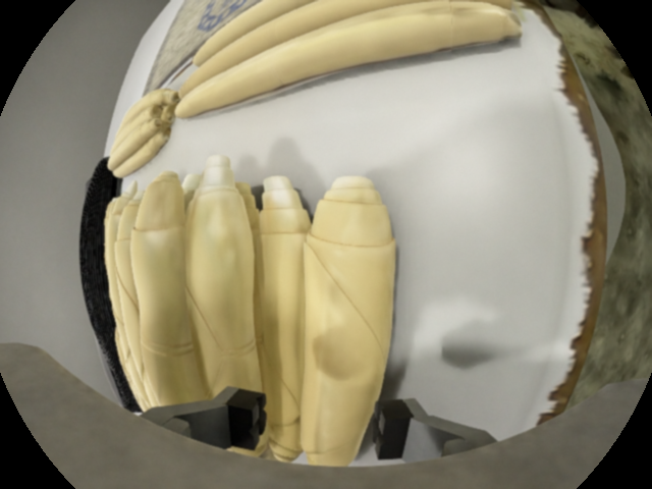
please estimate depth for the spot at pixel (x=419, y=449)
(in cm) 5.0 cm.
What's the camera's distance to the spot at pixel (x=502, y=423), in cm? 7.7 cm.
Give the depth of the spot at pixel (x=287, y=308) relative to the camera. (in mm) 106 mm.
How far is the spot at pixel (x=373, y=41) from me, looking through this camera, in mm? 87 mm.
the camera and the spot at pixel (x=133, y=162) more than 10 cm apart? Yep.
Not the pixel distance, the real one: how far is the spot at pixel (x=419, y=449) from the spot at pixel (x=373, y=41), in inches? 6.5 in.
